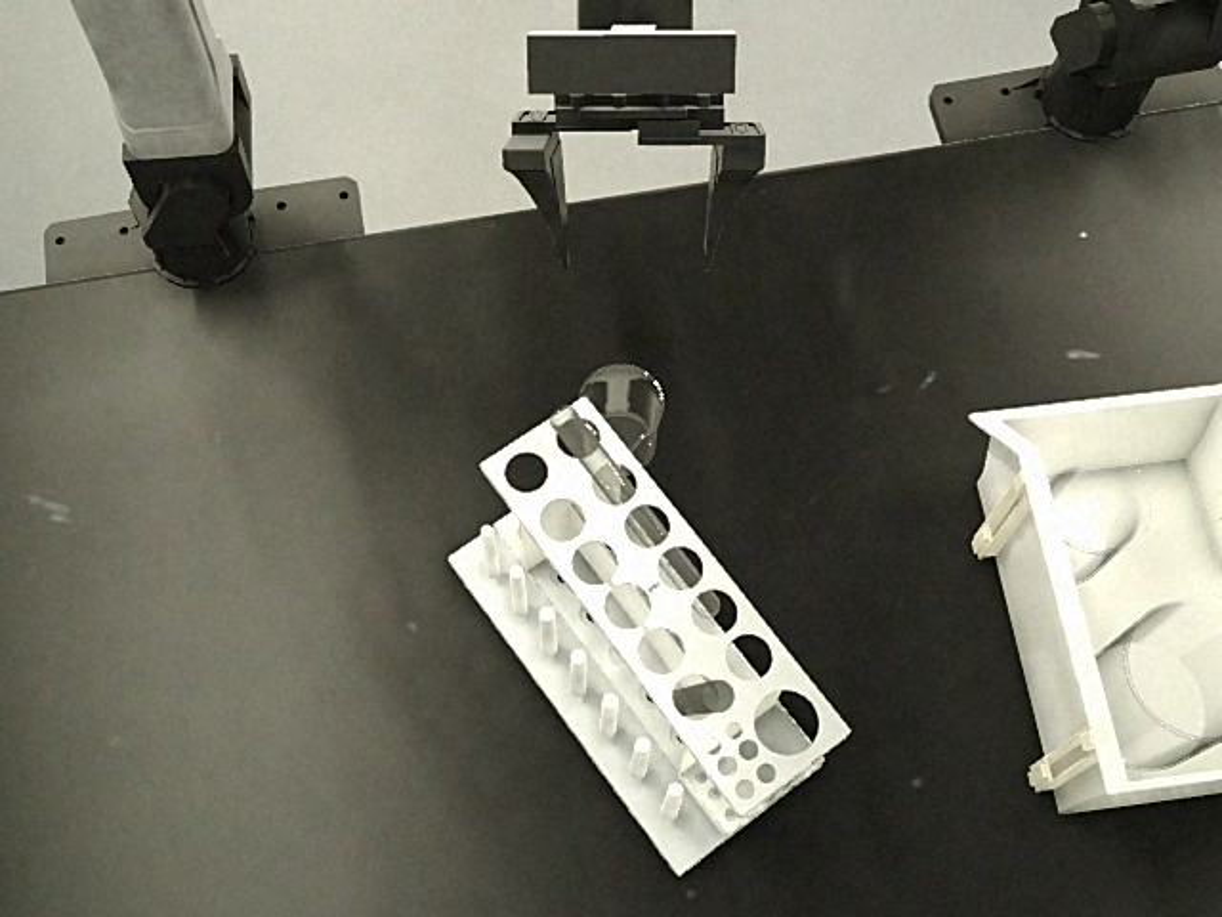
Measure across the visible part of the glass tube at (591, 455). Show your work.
Real span ≈ 6.1 cm
Edge pixels: (557, 410), (627, 502)
Apparent span = √((627 − 557)² + (502 − 410)²) = 116 px
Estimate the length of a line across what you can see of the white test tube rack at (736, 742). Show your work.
Real span ≈ 22.2 cm
Edge pixels: (494, 456), (767, 807)
Apparent span = √((767 − 494)² + (807 − 456)²) = 445 px
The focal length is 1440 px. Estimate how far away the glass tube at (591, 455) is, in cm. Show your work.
Distance from the camera = focal length × real span ÷ apparent span = 1440 × 6.1 ÷ 116 = 75.7 cm
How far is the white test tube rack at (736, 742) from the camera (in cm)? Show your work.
Distance from the camera = focal length × real span ÷ apparent span = 1440 × 22.2 ÷ 445 = 71.8 cm
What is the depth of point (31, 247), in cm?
180.2
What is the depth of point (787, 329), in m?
0.888
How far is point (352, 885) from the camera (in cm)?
75.7
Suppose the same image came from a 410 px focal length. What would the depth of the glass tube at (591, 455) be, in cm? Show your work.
Distance from the camera = focal length × real span ÷ apparent span = 410 × 6.1 ÷ 116 = 21.6 cm
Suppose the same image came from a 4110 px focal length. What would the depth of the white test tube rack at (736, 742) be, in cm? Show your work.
Distance from the camera = focal length × real span ÷ apparent span = 4110 × 22.2 ÷ 445 = 205.0 cm
